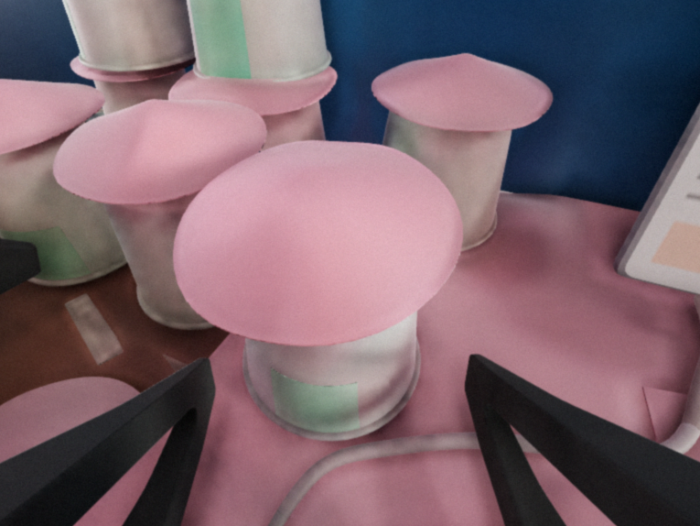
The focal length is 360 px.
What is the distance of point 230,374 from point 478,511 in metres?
0.09

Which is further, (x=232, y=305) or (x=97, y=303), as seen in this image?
(x=97, y=303)

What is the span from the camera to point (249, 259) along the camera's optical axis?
0.08m

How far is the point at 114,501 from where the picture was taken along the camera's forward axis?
0.11 m

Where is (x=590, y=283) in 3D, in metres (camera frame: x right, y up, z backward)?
(0.112, -0.010, -0.173)

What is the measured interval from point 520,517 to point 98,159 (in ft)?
0.50

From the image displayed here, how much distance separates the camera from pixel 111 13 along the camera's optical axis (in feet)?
0.54

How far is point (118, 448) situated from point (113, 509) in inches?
2.45

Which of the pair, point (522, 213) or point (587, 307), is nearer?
point (587, 307)

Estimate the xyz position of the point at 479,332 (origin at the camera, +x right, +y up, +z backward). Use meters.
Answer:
(0.054, -0.029, -0.153)

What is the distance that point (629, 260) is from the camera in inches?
6.78

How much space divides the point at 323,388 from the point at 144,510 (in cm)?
5.2

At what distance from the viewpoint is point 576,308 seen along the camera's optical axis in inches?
6.39

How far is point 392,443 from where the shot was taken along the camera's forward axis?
118 mm

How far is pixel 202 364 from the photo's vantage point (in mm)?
103

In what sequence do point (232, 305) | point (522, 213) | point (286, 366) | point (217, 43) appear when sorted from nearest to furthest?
1. point (232, 305)
2. point (286, 366)
3. point (217, 43)
4. point (522, 213)

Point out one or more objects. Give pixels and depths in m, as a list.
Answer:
- pink topped white cup (312, 231): 0.079 m
- white cable (470, 440): 0.118 m

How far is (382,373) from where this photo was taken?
4.26 inches
